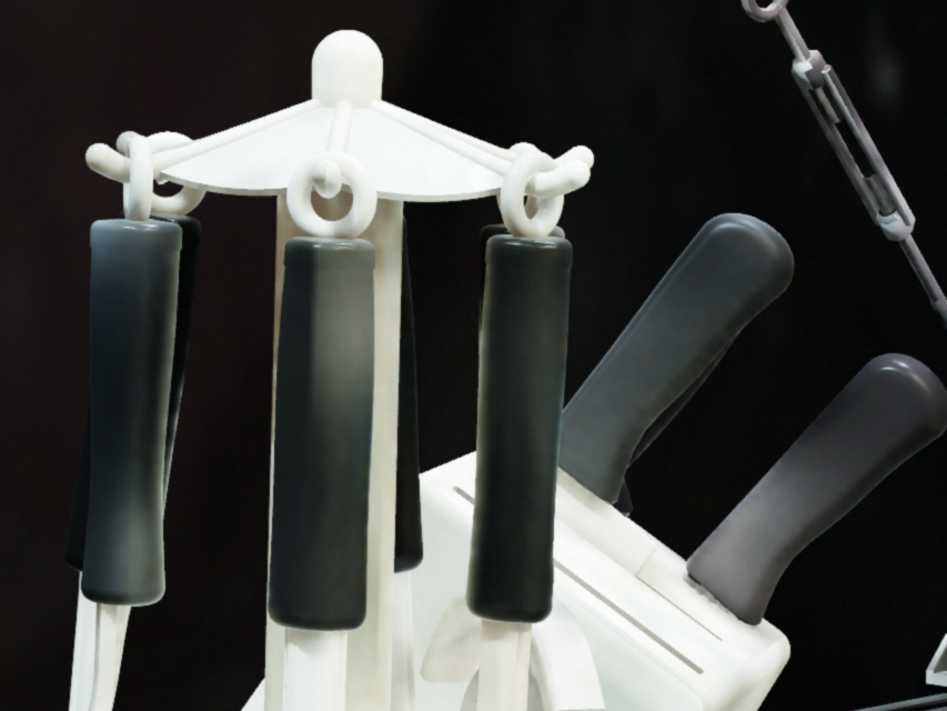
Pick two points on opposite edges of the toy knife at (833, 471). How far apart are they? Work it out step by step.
True span ≈ 5.6 cm
Edges: (713, 597), (931, 370)
Span in the image = sqrt((931 - 713)^2 + (597 - 370)^2) = 315 px
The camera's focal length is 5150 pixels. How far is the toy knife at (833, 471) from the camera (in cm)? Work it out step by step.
Distance from the camera = focal length * true span / span in the image = 5150 * 5.6 / 315 = 91.6 cm
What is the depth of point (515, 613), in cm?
77.0
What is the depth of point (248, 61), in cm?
115.0
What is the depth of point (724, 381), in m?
1.304
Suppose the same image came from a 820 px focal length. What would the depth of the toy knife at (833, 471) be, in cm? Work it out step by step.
Distance from the camera = focal length * true span / span in the image = 820 * 5.6 / 315 = 14.6 cm
